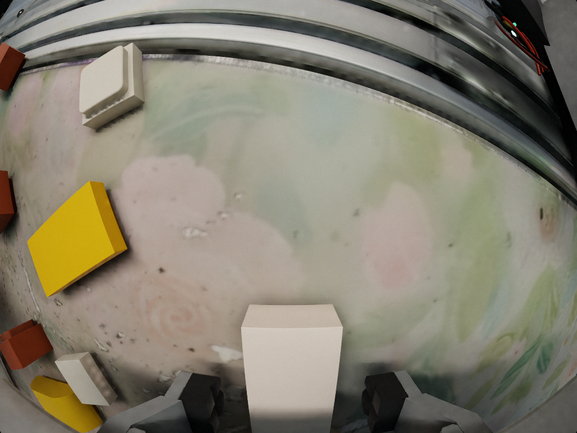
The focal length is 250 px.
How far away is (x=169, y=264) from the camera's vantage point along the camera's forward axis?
9.3cm

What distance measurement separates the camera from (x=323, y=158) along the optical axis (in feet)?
0.299

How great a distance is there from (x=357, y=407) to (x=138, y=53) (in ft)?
0.673

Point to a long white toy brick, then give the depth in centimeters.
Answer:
(301, 384), 7.1 centimeters

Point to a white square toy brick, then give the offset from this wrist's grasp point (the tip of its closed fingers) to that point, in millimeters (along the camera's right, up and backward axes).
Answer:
(119, 74), offset (-72, 123, 2)

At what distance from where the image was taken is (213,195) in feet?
0.300

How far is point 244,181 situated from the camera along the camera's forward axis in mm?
91

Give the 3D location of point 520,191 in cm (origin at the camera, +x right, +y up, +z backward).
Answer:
(12.6, 1.4, -9.2)

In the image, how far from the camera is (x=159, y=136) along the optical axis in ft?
0.296

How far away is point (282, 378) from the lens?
71mm

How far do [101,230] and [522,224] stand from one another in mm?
203

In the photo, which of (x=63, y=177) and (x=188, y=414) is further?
(x=63, y=177)

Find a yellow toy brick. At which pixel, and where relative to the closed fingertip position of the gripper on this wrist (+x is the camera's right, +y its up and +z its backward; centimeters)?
(83, 244), offset (-8.7, 5.2, -0.2)

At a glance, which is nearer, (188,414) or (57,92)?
(188,414)

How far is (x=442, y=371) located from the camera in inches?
3.81

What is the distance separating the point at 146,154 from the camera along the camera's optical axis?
0.297 ft

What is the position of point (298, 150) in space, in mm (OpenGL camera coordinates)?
(4, 25, -91)

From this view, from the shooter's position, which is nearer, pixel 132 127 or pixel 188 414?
pixel 188 414

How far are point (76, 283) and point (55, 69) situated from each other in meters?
0.134

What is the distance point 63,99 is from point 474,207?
0.223 m

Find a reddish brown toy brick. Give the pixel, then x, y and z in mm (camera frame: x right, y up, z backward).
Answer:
[34, 335], at (-163, -77, -85)
